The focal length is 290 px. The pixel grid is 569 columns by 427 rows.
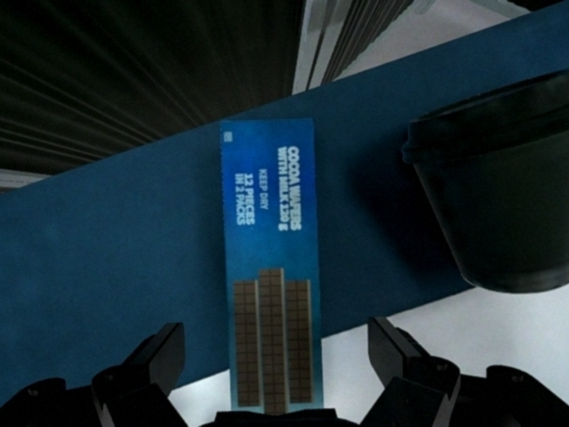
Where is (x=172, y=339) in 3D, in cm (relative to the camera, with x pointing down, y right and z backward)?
(5.2, -4.7, -11.9)

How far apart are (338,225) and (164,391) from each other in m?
0.146

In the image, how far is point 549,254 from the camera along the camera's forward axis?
153 millimetres

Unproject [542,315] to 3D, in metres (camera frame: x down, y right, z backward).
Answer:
(0.073, 0.186, -0.218)

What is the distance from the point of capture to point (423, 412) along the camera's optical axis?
6.6 cm

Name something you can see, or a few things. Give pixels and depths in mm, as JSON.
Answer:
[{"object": "blue wafer box", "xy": [284, 193], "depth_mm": 161}]

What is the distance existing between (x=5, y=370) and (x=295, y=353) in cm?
21.9

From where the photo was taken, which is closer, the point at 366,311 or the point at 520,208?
the point at 520,208

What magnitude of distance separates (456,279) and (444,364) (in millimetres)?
148

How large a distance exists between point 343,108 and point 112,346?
241 mm

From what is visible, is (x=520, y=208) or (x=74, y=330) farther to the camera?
(x=74, y=330)

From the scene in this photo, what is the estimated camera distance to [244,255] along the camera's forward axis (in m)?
0.161

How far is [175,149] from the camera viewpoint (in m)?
0.208

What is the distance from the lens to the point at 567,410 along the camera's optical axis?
7.3 centimetres

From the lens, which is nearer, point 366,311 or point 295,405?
point 295,405

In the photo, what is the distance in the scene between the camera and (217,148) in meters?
0.209

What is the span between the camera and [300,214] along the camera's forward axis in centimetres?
16.2

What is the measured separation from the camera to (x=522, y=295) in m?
0.217
